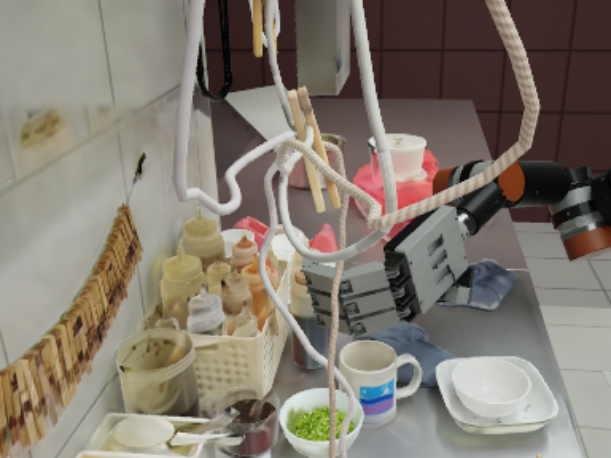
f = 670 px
(1) please estimate depth for the spot at pixel x=363, y=396
Report lengths in inches. Just the number.
Solution: 36
(2) From where the camera sits, does the spot at pixel x=268, y=347 lie nearer than the spot at pixel x=498, y=255? Answer yes or no.
Solution: yes
(3) Who is nearer to the camera, the spot at pixel x=236, y=120 or the spot at pixel x=490, y=310?
Solution: spot at pixel x=490, y=310
